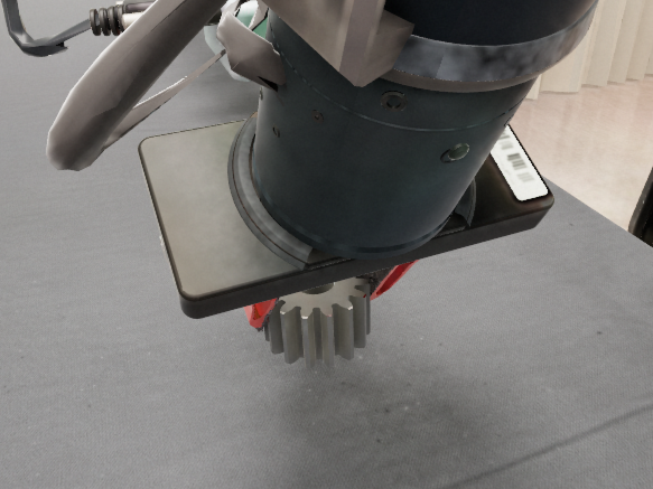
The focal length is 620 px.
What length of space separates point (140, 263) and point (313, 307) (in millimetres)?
194

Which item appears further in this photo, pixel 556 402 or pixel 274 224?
pixel 556 402

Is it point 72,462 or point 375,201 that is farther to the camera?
point 72,462

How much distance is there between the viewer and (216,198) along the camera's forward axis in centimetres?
16.1

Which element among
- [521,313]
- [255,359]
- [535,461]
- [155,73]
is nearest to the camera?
[155,73]

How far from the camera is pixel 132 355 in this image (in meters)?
0.315

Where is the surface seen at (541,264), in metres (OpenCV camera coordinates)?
(0.130, 0.012, 0.375)

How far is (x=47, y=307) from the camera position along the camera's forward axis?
0.348 metres

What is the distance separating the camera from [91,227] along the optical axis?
41.9 cm

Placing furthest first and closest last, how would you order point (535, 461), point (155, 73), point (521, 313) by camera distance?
1. point (521, 313)
2. point (535, 461)
3. point (155, 73)

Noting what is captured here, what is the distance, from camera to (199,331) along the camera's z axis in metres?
0.329

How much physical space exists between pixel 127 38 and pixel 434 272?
0.319 metres

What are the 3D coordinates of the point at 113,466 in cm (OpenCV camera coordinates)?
(-8.9, 9.3, 26.0)

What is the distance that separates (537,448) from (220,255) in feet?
0.594

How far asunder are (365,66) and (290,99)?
0.035 m

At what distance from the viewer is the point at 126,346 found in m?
0.321

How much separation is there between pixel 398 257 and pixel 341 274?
0.017 metres

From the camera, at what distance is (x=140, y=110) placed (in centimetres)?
10.5

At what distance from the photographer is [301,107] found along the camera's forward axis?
0.120 metres

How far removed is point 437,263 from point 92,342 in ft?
0.662

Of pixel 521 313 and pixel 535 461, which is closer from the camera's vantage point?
pixel 535 461

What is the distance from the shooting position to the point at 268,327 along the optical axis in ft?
0.770

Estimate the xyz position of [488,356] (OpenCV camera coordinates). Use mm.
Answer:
(81, 56, 310)
